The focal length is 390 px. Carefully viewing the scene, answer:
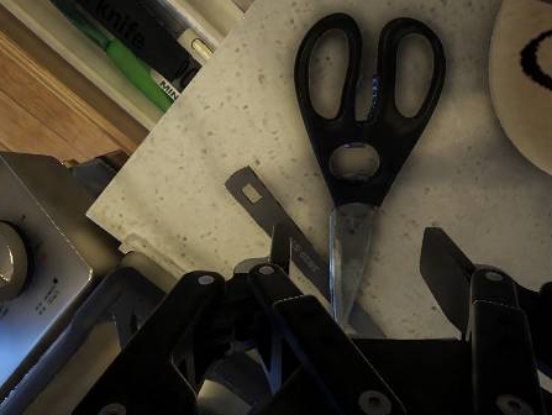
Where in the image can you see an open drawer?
[125,136]

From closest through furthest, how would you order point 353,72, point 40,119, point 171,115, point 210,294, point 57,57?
point 210,294
point 353,72
point 171,115
point 57,57
point 40,119

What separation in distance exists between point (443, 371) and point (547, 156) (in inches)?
6.40

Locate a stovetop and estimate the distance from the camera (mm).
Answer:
(135, 289), 229 mm

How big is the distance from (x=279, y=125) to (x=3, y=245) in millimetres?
182

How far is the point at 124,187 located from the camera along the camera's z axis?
0.254 metres

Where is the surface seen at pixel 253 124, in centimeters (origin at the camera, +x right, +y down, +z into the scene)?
(-1.4, -5.2, 23.8)

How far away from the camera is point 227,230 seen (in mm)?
260

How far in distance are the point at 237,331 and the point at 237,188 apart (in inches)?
5.54

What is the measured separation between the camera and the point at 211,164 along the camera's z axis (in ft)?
0.810

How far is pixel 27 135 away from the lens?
3.834 ft

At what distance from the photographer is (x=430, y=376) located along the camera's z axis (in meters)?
0.086

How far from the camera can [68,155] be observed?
3.880 feet

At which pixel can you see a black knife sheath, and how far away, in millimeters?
(133, 19), 349 millimeters

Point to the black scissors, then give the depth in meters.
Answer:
(357, 230), 0.246 meters

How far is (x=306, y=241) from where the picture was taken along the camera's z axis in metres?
0.257

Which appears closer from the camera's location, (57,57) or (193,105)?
(193,105)

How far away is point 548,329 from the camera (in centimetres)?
11.3

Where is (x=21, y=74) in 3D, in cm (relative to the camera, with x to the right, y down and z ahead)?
(-73.1, -38.2, 111.7)

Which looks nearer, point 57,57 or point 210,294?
point 210,294

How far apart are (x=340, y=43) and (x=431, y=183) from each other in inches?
4.09
